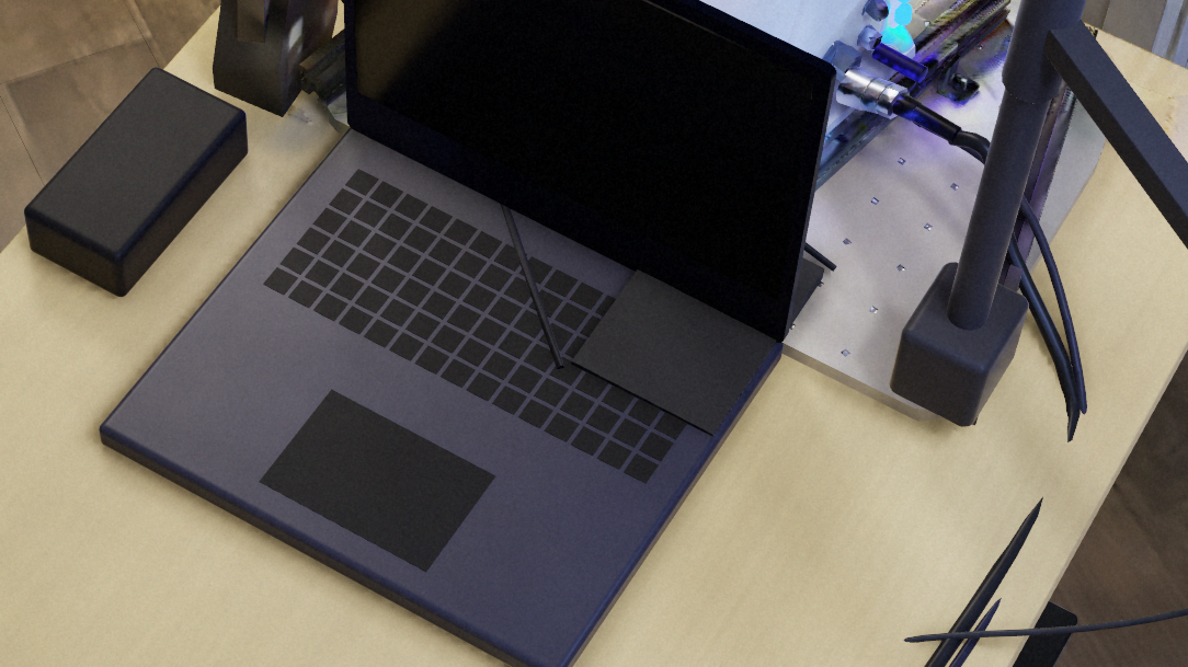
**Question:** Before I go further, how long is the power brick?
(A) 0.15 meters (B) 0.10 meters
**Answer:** A

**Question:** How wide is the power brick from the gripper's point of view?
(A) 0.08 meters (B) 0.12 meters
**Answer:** A

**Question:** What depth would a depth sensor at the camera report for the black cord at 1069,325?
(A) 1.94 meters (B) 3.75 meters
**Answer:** A

